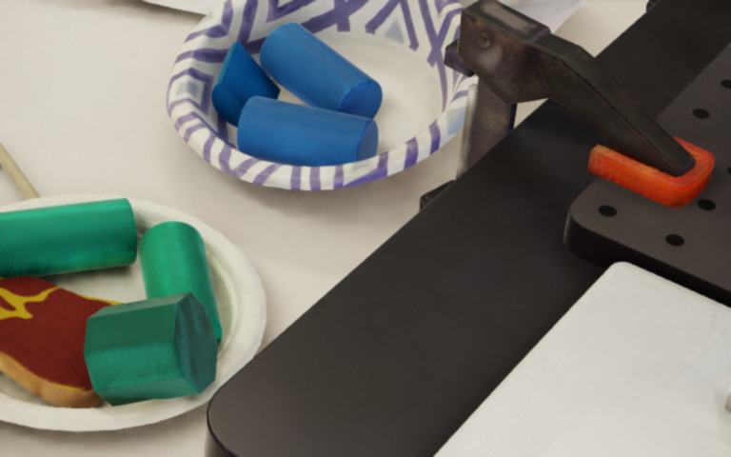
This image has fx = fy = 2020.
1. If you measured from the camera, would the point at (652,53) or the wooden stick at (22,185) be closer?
the point at (652,53)
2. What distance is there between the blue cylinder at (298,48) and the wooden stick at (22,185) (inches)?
5.8 inches
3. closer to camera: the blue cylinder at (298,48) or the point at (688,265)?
the point at (688,265)
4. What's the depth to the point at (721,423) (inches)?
24.0 inches
